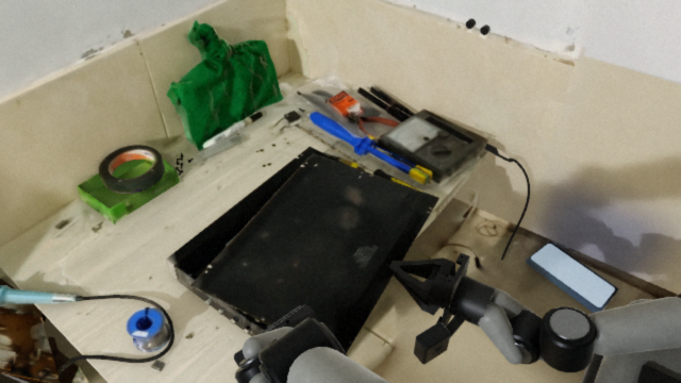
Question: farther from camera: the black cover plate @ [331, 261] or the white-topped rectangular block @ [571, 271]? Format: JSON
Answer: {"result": "white-topped rectangular block"}

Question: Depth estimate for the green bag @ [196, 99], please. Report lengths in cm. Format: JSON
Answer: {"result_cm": 98.7}

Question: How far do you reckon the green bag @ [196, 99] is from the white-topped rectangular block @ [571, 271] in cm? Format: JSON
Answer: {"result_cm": 78.6}

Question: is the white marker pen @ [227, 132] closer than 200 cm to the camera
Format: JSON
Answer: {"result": true}

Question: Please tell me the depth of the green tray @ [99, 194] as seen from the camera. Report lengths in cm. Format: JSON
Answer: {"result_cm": 95.2}

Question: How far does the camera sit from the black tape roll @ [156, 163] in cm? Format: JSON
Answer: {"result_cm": 93.9}

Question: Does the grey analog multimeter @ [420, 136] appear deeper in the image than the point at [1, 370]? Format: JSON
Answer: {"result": true}

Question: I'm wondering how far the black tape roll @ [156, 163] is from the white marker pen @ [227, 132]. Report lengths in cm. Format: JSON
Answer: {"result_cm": 17.0}

